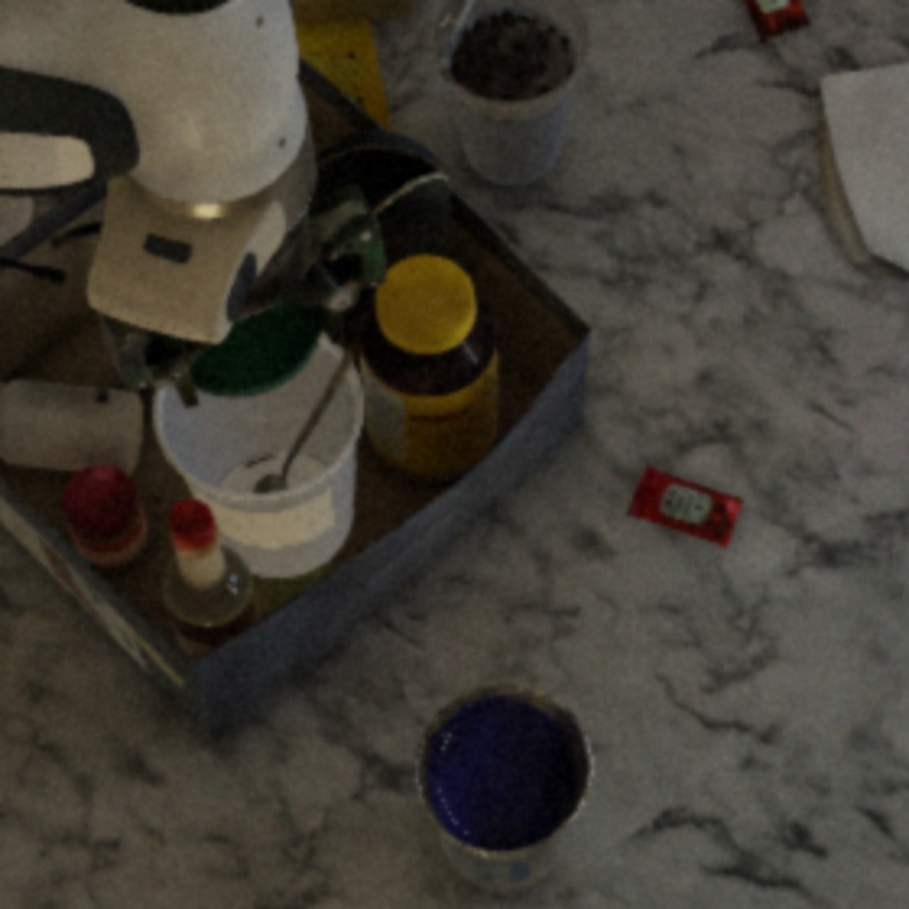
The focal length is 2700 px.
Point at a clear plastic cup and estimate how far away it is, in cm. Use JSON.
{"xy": [517, 141], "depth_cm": 166.0}
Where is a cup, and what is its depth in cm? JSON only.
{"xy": [511, 871], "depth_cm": 149.5}
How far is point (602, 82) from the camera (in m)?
1.75
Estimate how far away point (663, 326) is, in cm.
169.1
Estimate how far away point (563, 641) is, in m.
1.61
